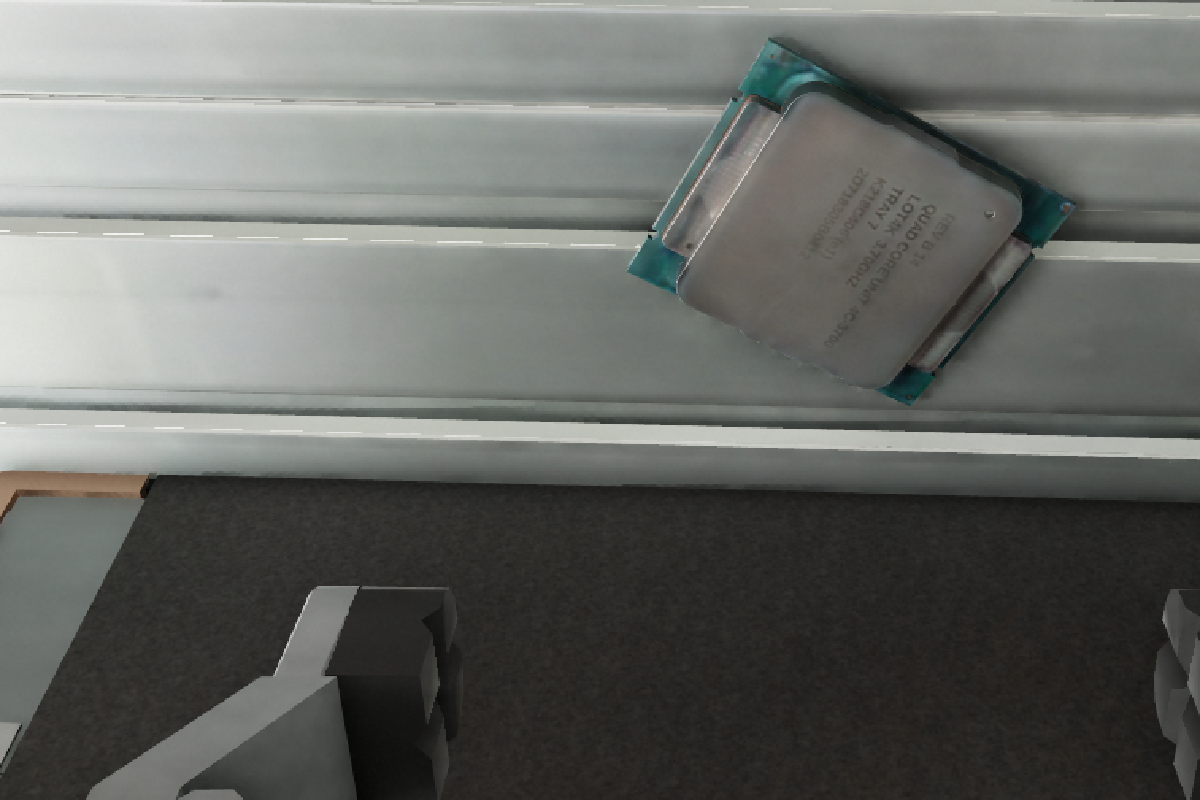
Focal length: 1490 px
the cpu span across	0.05 metres
